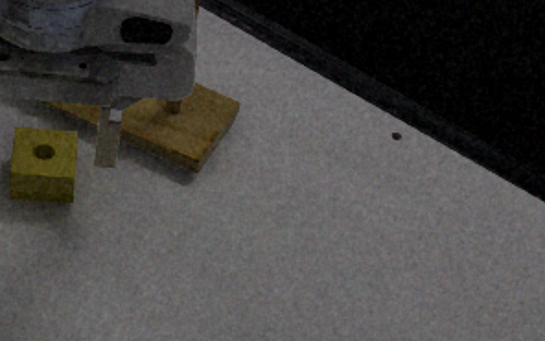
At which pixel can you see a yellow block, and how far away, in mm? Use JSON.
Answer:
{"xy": [52, 179], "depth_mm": 774}

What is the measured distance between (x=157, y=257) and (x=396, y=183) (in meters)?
0.234

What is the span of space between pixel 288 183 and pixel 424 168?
13.2cm

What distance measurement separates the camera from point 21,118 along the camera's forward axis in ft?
2.783

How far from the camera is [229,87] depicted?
92.7 cm

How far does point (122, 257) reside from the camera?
0.770 meters

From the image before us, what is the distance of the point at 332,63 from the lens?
99.0 centimetres

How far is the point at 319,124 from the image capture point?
36.11 inches

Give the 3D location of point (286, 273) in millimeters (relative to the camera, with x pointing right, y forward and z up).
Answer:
(11, 791, -82)

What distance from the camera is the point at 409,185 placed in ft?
2.908

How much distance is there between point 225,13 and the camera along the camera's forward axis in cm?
102.6

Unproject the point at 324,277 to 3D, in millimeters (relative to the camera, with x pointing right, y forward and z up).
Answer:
(42, 796, -85)

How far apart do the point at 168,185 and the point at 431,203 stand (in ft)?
0.757

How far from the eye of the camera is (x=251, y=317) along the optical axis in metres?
0.755
